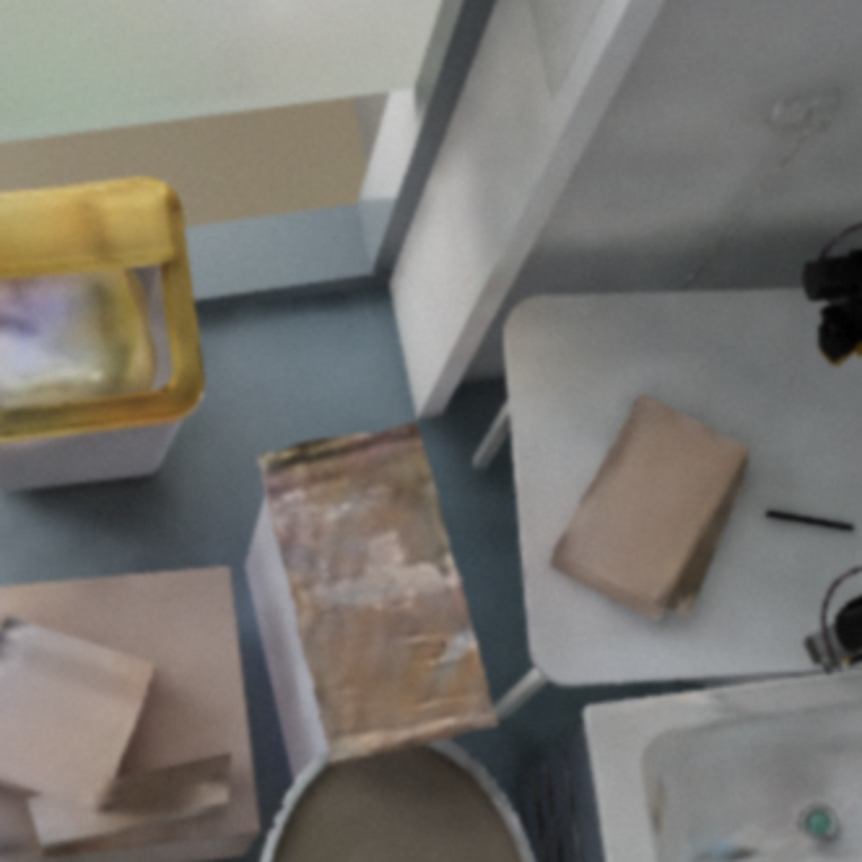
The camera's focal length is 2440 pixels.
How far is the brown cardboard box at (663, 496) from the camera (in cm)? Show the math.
Physical span ~ 29.9 cm
Edge pixels: (613, 599), (700, 423)
Span in the image = sqrt((700 - 613)**2 + (599 - 423)**2) = 196 px
Distance = focal length * physical span / span in the image = 2440 * 29.9 / 196 = 372.2 cm
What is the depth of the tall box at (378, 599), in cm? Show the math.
Physical span ~ 48.3 cm
Edge pixels: (337, 436), (415, 746)
Span in the image = sqrt((415 - 337)**2 + (746 - 436)**2) = 320 px
Distance = focal length * physical span / span in the image = 2440 * 48.3 / 320 = 368.3 cm
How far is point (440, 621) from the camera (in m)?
3.646
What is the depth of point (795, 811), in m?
3.722
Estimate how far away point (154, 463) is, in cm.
424.6
